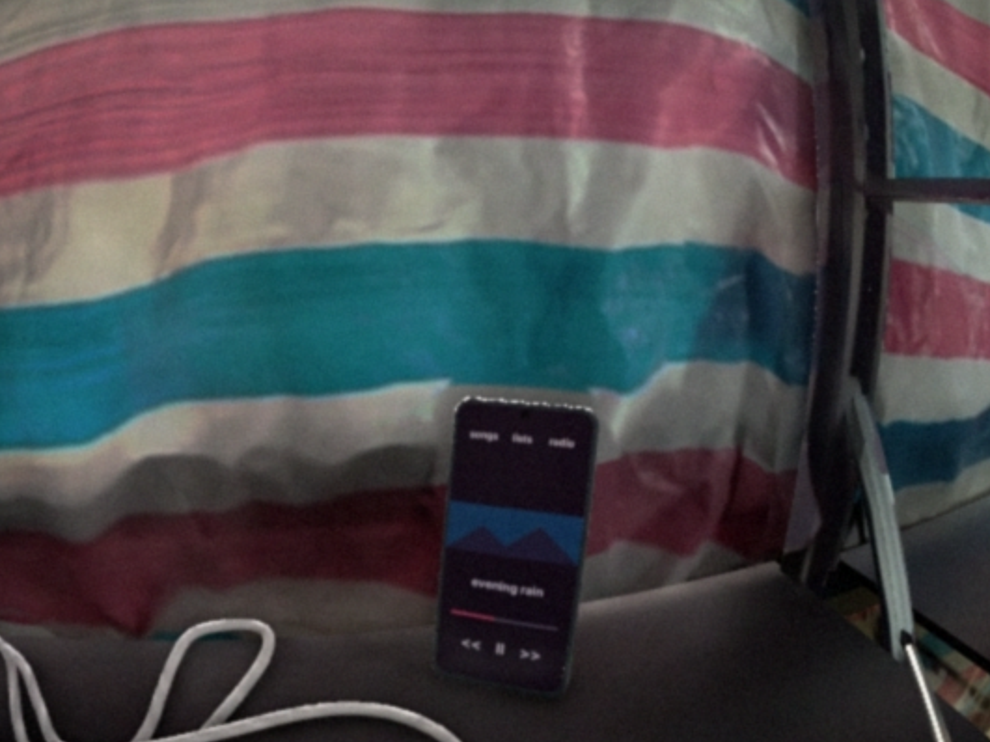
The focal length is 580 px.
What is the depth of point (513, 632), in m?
0.286
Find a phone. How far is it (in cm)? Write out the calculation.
Pixel: (521, 631)
Endpoints: (441, 540), (585, 555)
Span in the image = √((585 − 441)² + (555 − 540)²) = 145 px
Real span ≈ 7.5 cm
Depth = focal length × real span / span in the image = 580 × 7.5 / 145 = 30.0 cm
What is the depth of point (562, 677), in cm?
27.8
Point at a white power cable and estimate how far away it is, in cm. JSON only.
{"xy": [207, 733], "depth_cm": 22.7}
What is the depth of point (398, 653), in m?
0.319
